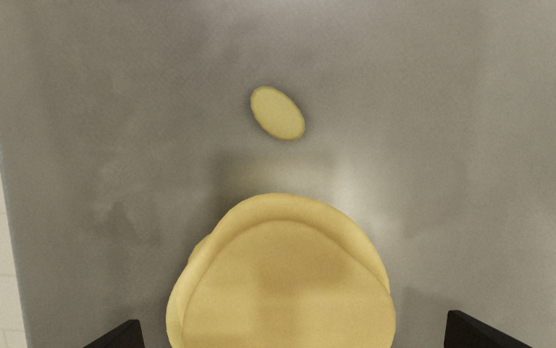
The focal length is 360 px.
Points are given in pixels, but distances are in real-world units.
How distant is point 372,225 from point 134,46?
102 mm

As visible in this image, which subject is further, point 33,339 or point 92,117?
point 33,339

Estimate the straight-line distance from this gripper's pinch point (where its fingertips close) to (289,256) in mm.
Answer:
22

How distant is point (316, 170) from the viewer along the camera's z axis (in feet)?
0.421

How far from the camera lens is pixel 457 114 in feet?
0.400

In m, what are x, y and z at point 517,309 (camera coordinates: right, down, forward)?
(0.096, 0.054, 0.146)

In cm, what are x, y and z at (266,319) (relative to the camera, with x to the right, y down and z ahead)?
(-0.4, 4.6, 11.6)

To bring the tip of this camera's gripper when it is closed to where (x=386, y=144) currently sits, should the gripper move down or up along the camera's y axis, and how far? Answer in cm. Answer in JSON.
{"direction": "up", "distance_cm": 5.7}

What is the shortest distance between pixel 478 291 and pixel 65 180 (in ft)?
0.532

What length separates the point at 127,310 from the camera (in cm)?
14.7

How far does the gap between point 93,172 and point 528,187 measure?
155 mm

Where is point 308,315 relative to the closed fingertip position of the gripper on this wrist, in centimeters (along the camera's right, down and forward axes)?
(0.5, -0.2, 0.8)

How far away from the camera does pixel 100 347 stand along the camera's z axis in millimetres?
86

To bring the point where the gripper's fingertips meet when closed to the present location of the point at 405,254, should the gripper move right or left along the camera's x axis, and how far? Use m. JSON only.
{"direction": "right", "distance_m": 0.044}

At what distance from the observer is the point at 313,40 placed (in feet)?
0.377

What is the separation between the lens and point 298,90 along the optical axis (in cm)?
12.0

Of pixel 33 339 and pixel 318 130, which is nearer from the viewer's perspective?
pixel 318 130

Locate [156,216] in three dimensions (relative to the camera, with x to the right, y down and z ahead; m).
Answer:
(-0.045, 0.016, 0.134)

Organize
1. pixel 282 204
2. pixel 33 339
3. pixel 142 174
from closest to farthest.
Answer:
pixel 282 204 → pixel 142 174 → pixel 33 339

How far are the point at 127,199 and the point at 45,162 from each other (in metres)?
0.031

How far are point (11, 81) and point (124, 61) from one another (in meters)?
0.039

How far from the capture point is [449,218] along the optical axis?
0.134m

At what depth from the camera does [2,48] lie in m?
0.117

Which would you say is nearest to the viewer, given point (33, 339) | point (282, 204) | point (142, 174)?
point (282, 204)

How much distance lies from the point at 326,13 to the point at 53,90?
0.093m

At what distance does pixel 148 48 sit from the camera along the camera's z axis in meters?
0.116

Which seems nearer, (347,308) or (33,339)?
(347,308)
